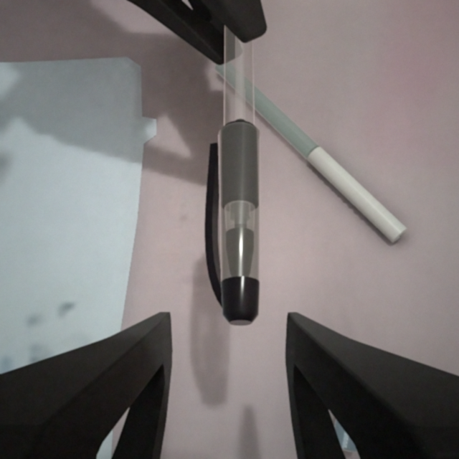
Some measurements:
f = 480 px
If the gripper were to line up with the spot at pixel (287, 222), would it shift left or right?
right

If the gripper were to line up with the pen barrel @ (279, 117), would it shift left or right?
right

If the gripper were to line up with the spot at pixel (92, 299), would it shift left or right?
left

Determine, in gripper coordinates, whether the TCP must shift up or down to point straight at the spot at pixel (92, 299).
down

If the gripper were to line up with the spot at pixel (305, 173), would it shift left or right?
right

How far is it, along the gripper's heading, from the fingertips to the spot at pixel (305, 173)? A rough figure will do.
12 cm

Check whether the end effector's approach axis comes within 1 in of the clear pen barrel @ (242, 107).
no

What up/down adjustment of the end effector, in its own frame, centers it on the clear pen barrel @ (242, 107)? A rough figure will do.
up: 5 cm

